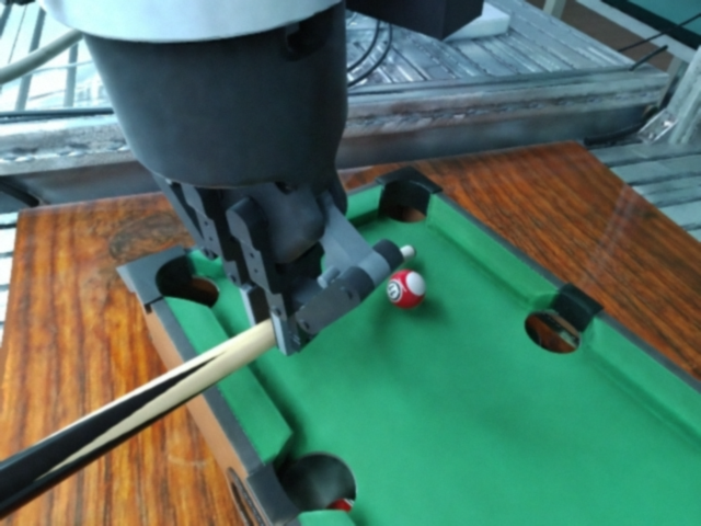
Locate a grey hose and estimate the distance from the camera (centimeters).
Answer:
(68, 42), 50.0 centimeters

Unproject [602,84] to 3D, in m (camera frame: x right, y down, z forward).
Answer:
(0.298, -0.210, 0.602)

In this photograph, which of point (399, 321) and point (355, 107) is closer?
point (399, 321)

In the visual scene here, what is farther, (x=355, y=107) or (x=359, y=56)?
(x=359, y=56)

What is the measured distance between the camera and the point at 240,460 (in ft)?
0.76

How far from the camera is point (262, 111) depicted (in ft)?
0.45

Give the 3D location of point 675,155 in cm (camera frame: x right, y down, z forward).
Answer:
(40.4, -13.4, 63.6)

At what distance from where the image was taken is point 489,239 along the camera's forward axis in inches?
14.21

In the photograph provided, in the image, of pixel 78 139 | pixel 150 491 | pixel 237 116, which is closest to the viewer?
pixel 237 116

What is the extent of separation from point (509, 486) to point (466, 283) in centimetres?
13.9

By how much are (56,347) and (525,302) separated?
12.67 inches

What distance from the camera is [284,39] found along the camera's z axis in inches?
5.00

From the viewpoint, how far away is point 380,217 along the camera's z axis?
0.40m

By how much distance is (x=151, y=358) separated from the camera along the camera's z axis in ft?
1.17

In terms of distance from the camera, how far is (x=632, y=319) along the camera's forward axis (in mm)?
417

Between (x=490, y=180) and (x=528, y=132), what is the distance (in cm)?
12.8

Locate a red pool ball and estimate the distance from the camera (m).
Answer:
(408, 296), 0.311 m

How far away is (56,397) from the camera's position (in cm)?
33.0

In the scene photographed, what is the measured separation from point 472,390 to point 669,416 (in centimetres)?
10.4
